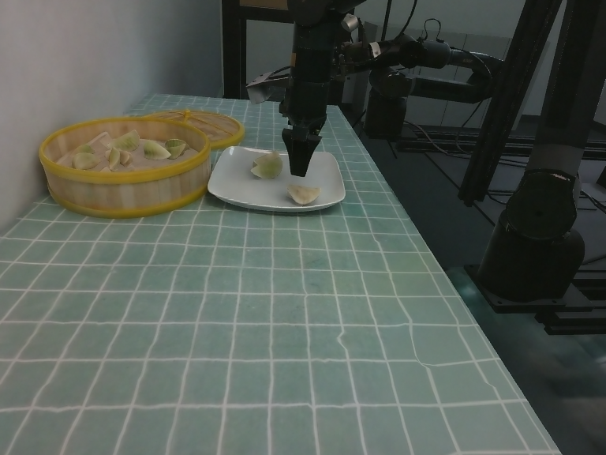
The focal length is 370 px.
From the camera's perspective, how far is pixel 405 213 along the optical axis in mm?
646

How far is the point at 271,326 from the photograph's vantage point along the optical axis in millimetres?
407

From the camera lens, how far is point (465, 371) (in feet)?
1.244

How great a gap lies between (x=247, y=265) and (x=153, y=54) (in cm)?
106.1

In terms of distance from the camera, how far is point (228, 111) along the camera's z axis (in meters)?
1.053

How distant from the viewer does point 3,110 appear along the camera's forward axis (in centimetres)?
50.8

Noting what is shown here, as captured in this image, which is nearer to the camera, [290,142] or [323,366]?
[323,366]

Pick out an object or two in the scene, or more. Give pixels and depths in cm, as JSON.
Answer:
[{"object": "bamboo steamer basket", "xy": [72, 190], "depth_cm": 53.9}, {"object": "green dumpling", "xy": [271, 172], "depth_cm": 69.8}, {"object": "cream dumpling", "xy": [293, 190], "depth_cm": 62.4}]

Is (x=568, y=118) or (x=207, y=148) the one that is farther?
(x=207, y=148)

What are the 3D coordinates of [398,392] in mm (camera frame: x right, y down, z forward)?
(90, 155, 352)

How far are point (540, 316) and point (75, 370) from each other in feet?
1.732

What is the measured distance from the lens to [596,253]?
0.623 m

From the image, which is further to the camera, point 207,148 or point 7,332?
point 207,148

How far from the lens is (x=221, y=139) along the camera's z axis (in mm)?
826

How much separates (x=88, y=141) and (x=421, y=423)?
701 millimetres

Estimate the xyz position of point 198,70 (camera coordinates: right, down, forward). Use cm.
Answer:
(-61.3, -91.9, 219.6)

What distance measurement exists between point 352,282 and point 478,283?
0.514 ft

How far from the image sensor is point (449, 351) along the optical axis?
40.0cm
